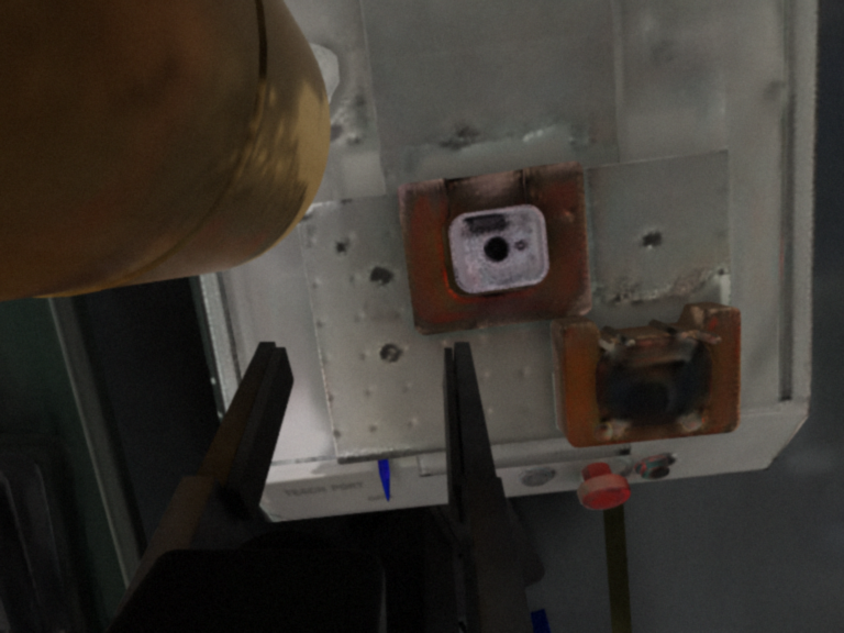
Operator: Can I get the width of the red emergency stop button located at <598, 476>? Tell me briefly.
Robot: The red emergency stop button located at <598, 476>: about 3.0 cm.
Operator: Straight-line distance, the red emergency stop button located at <598, 476> to the dark round switch located at <645, 466>? Tell me briefly.
Robot: About 3.8 cm apart.
Operator: What distance is the dark round switch located at <645, 466> from the camera at? Tell me briefly.
Robot: The dark round switch located at <645, 466> sits about 30.3 cm away.
